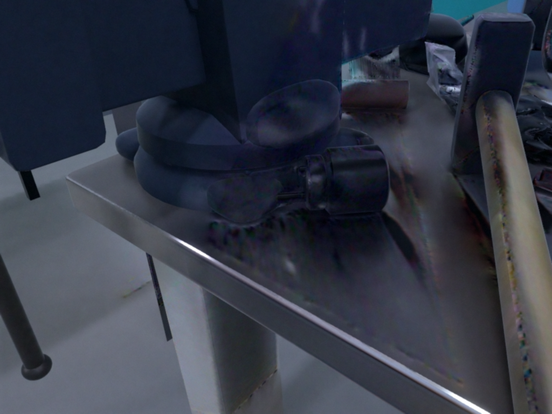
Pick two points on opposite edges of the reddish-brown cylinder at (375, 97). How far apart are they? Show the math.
True size ≈ 3.3 cm
Edge pixels: (375, 79), (375, 108)
Size in pixels = 108 - 79 = 29 px
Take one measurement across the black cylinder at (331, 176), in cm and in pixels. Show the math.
True size ≈ 4.9 cm
Edge pixels: (329, 147), (334, 214)
Size in pixels = √((334 - 329)² + (214 - 147)²) = 67 px
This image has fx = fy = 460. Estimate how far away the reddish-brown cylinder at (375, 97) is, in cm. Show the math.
Distance = focal length × true size / size in pixels = 460 × 3.3 / 29 = 52.3 cm
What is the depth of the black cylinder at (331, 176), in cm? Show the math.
Distance = focal length × true size / size in pixels = 460 × 4.9 / 67 = 33.6 cm
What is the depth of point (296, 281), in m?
0.294
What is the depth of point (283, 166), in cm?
37.0
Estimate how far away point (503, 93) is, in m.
0.355
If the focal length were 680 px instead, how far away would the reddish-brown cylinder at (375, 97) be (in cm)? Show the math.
Distance = focal length × true size / size in pixels = 680 × 3.3 / 29 = 77.4 cm
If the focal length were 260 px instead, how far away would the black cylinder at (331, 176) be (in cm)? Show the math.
Distance = focal length × true size / size in pixels = 260 × 4.9 / 67 = 19.0 cm
